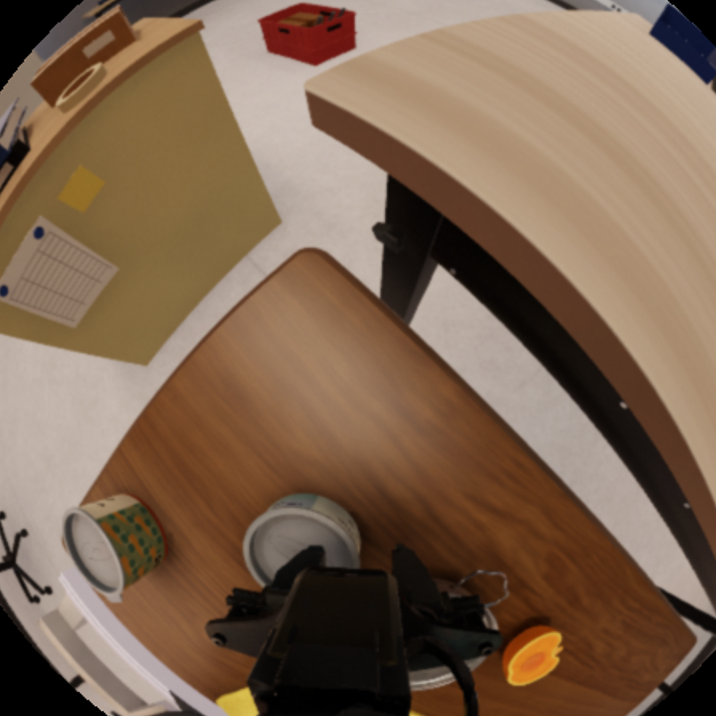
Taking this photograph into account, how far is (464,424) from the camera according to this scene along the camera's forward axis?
0.584 ft

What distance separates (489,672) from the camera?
14.8cm

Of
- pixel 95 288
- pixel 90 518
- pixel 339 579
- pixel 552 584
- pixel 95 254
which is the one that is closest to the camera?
pixel 339 579

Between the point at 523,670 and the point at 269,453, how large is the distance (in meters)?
0.248

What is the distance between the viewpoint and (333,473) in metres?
0.178

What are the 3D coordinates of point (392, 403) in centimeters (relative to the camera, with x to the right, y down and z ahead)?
(2.0, 2.7, 18.2)

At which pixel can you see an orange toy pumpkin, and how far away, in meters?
[536,660], 0.123 meters

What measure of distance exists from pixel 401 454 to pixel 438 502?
0.128 feet

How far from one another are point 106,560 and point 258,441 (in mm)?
144

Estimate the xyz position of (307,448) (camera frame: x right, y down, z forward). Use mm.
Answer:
(-30, 54, 181)

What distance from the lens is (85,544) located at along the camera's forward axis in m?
0.130

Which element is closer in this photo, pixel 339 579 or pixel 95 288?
pixel 339 579

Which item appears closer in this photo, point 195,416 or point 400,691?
point 400,691

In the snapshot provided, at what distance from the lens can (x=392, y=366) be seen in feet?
0.606

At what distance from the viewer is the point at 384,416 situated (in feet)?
0.594

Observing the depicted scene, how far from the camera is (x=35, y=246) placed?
34.7 cm

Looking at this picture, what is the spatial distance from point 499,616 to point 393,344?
215mm

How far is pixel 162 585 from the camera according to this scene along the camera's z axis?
0.561ft
